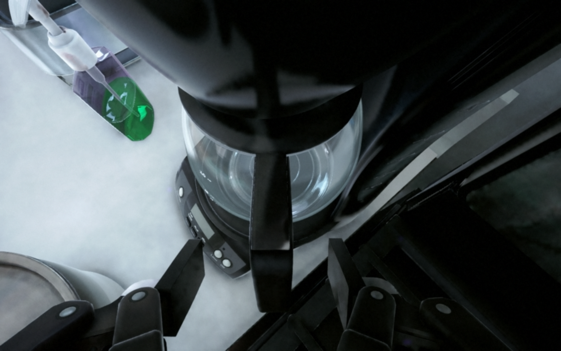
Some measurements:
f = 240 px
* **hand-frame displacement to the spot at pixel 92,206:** Left: 233 millimetres, down: 39 millimetres and forward: 171 millimetres
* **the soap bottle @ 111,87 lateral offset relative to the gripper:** Left: 177 millimetres
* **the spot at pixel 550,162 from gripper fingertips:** 166 millimetres
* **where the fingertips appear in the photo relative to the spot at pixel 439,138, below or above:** Below
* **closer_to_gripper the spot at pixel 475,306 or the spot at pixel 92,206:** The spot at pixel 475,306
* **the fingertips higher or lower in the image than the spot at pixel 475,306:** Higher
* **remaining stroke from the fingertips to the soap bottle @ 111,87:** 160 millimetres
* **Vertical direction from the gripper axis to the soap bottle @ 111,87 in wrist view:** Up
